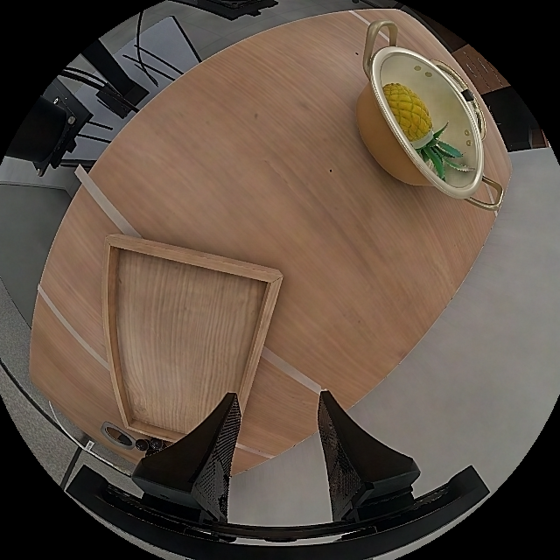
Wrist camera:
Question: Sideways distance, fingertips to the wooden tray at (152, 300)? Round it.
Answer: 12 centimetres to the left to line up with the wooden tray.

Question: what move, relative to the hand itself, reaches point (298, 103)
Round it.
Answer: I'd say 2 centimetres to the right, 23 centimetres up and 9 centimetres forward.

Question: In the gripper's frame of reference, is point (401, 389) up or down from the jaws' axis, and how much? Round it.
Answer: The up/down offset of point (401, 389) from the tool axis, in the gripper's frame, is 9 centimetres down.

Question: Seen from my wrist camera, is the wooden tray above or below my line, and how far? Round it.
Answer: I'd say 4 centimetres up.

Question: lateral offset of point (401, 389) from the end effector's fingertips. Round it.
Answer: Something like 16 centimetres to the right.

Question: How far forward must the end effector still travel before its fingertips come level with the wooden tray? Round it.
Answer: 7 centimetres along the approach axis.

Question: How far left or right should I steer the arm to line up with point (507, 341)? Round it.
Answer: That's 27 centimetres to the right.

